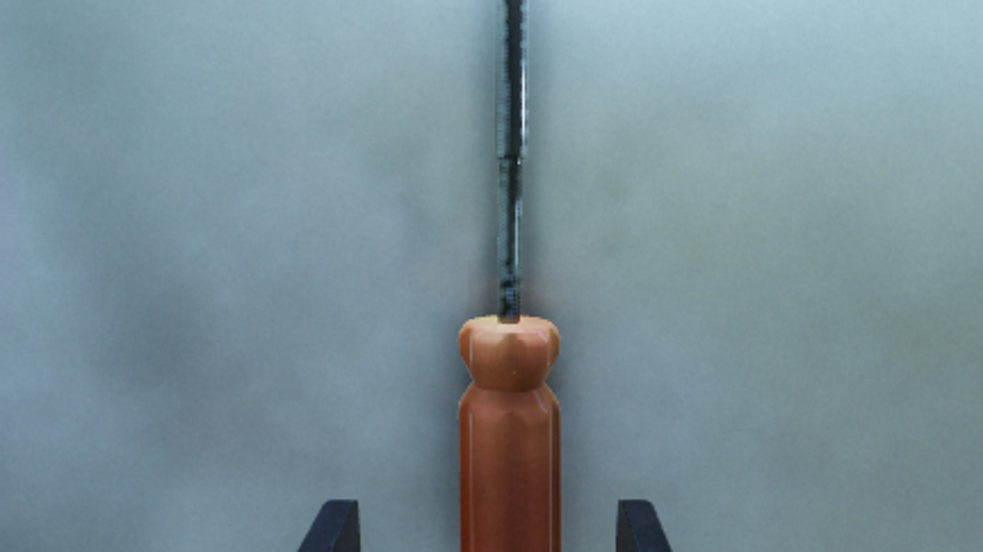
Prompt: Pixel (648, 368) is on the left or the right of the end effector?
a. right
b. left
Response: a. right

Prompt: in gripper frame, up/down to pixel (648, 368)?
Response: up: 15 mm

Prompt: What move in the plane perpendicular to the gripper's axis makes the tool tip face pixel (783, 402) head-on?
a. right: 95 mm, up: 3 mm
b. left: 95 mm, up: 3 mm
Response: a. right: 95 mm, up: 3 mm

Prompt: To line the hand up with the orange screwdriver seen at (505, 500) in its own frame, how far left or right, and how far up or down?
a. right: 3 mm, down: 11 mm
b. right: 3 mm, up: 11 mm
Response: a. right: 3 mm, down: 11 mm

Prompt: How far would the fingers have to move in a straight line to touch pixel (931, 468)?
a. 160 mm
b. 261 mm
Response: a. 160 mm

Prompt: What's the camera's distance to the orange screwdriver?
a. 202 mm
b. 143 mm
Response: b. 143 mm

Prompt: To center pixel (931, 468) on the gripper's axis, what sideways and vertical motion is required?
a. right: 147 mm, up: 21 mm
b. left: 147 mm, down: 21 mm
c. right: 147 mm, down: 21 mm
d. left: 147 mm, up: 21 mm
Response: c. right: 147 mm, down: 21 mm

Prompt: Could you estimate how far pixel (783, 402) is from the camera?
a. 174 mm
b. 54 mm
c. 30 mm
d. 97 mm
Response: a. 174 mm

